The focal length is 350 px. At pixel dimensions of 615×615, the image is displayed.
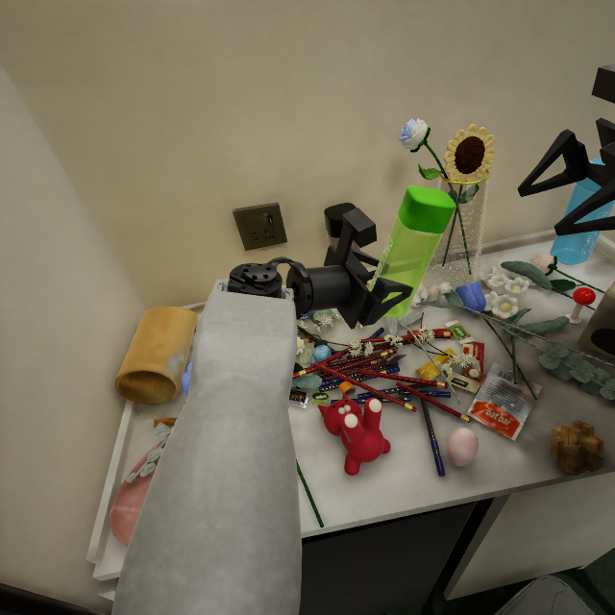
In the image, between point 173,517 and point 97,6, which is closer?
point 173,517

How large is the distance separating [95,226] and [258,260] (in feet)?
0.989

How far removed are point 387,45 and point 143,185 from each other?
1.475 feet

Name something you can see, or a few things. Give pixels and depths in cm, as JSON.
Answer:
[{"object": "red toy cat", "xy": [336, 421], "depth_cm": 50.6}, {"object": "snack wrapper", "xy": [509, 418], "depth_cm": 50.7}, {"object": "white blue rose", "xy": [418, 134], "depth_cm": 53.5}]

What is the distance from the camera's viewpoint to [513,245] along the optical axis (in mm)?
797

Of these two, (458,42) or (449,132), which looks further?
(449,132)

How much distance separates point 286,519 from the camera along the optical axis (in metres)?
0.212

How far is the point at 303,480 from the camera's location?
48.5cm

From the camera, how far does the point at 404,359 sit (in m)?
0.618

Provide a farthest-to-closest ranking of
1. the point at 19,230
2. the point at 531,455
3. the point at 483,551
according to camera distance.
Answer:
1. the point at 483,551
2. the point at 531,455
3. the point at 19,230

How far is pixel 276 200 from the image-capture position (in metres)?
0.665

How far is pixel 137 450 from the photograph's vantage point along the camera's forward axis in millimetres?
560

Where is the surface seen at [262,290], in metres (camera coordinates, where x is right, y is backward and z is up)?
(-0.050, -0.396, 0.019)

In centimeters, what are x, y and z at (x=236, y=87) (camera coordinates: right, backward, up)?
(-10.7, -53.9, 33.4)

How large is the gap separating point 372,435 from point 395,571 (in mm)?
409

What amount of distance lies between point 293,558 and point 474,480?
0.352 metres

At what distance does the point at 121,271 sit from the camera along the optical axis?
69.4 centimetres

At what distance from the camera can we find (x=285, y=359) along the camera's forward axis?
0.301 metres
